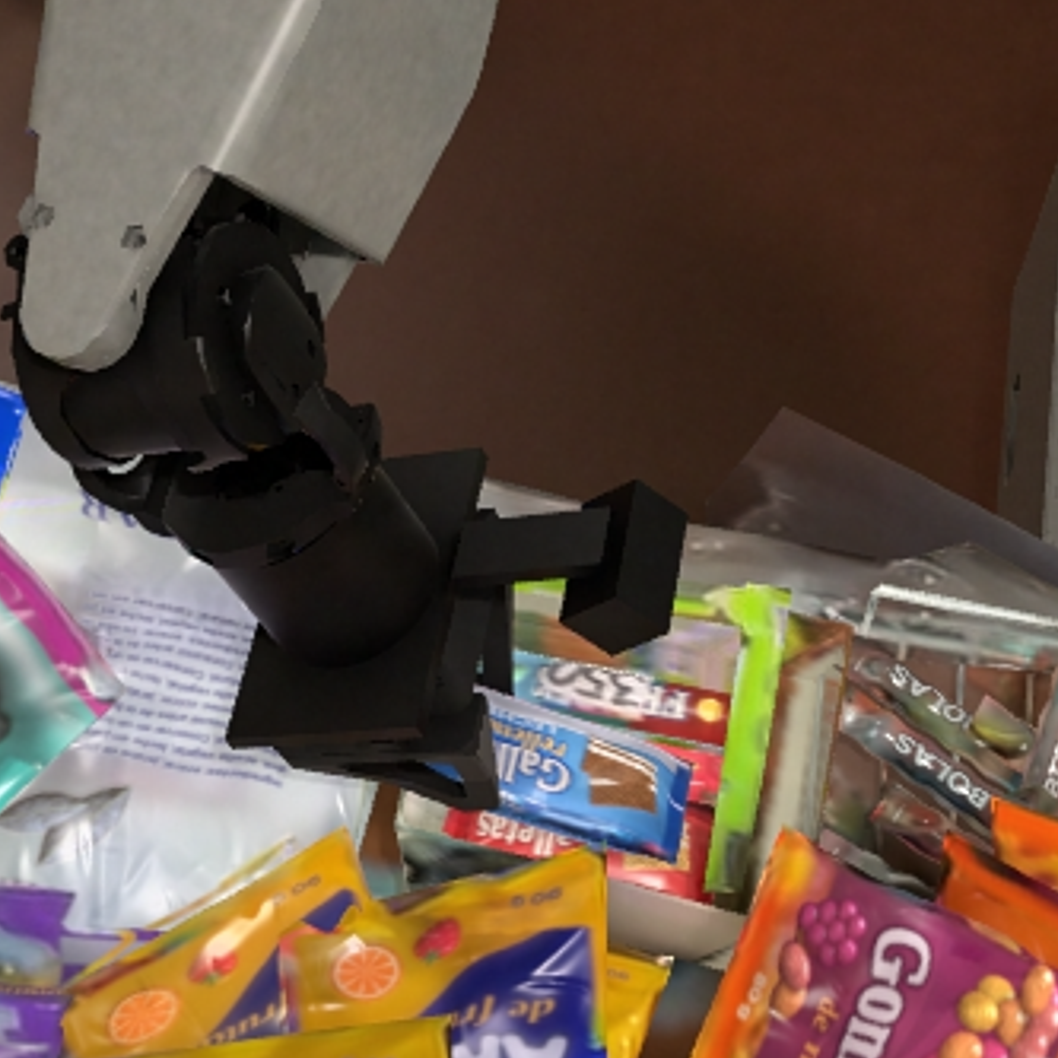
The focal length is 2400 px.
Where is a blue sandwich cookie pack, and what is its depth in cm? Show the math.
Position in the image: (548, 783)
Edges: (555, 831), (591, 724)
Apparent size = √((591 - 555)² + (831 - 724)²) = 113 px
Real size ≈ 3.8 cm
Distance = focal length · real size / apparent size = 2400 · 3.8 / 113 = 80.7 cm
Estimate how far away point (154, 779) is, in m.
0.791
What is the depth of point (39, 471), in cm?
86.7
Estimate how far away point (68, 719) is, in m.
0.779
